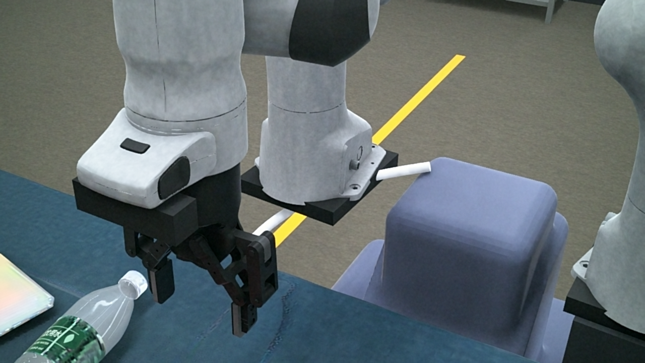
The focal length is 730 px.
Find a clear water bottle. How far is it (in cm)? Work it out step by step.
Position in the image: (83, 335)
Opposite edges: (64, 313), (104, 356)
Apparent size = sqrt((104 - 64)^2 + (356 - 313)^2) = 59 px
Physical size ≈ 6.3 cm
Distance from the camera = focal length * physical size / apparent size = 730 * 6.3 / 59 = 77.9 cm
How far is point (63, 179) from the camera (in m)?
2.480
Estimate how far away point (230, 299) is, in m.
0.897
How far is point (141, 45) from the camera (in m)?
0.470
